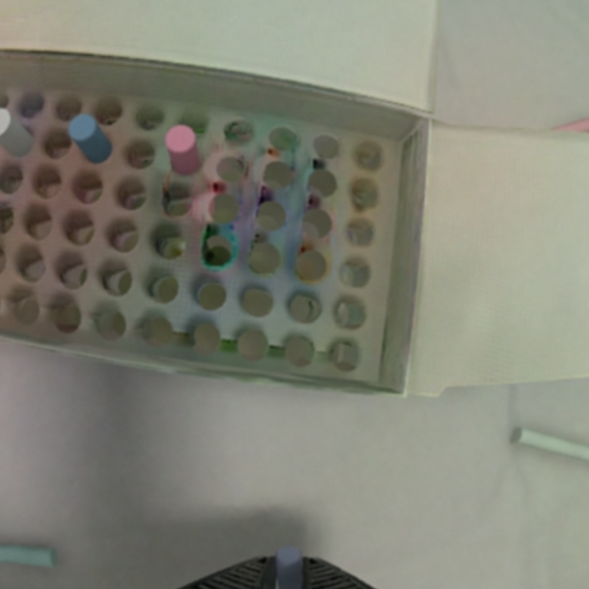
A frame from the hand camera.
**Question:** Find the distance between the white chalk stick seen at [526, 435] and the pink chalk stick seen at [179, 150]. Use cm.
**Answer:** 18.8

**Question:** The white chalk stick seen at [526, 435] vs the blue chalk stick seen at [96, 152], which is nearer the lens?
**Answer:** blue chalk stick

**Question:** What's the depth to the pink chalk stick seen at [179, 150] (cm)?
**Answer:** 11.2

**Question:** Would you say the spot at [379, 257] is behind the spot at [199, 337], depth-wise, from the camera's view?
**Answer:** no

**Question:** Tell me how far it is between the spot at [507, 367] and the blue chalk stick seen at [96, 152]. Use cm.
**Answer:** 12.3

